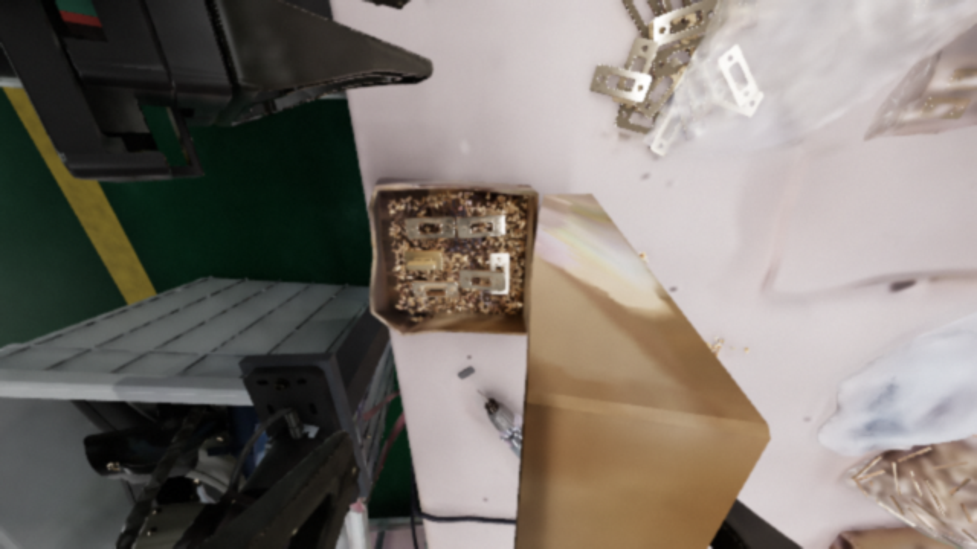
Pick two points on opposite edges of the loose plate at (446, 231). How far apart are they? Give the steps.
Real size ≈ 3.8 cm
Edge pixels: (406, 227), (454, 227)
Size in the image = 454 - 406 = 48 px
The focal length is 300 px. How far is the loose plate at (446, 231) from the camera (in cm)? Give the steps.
Distance from the camera = focal length × real size / size in the image = 300 × 3.8 / 48 = 23.8 cm
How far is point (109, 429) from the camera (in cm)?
76.9
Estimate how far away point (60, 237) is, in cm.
98.7
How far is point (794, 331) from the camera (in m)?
0.298
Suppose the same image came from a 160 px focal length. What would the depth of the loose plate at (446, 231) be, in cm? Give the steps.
Distance from the camera = focal length × real size / size in the image = 160 × 3.8 / 48 = 12.7 cm
